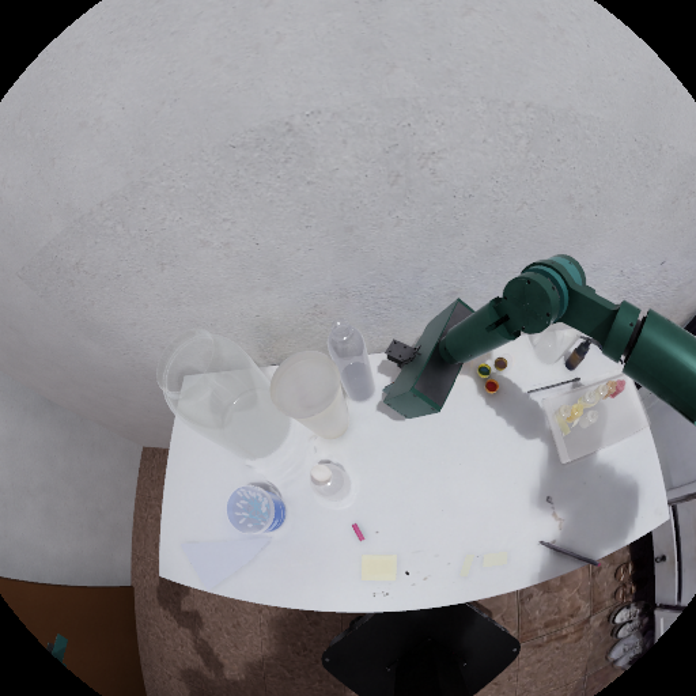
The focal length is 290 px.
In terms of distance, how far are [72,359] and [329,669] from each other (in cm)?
117.4

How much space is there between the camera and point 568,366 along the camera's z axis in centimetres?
47.0

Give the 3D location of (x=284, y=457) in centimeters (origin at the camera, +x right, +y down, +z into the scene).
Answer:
(-11.4, 19.7, 49.6)

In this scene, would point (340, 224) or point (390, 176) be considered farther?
point (340, 224)

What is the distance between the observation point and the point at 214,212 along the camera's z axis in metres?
0.28

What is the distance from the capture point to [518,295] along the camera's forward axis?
0.21m

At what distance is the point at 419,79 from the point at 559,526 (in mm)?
621

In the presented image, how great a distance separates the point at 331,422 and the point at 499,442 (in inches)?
11.45

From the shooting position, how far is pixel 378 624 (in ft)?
1.92

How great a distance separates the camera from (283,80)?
0.560ft

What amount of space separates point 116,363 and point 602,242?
3.377ft

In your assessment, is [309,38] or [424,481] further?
[424,481]

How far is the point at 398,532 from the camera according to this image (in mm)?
395

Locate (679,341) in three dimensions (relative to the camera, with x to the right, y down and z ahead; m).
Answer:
(0.238, -0.004, 0.113)

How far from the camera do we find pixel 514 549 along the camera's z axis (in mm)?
336

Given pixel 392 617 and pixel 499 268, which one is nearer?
pixel 499 268

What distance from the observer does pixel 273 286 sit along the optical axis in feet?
1.31
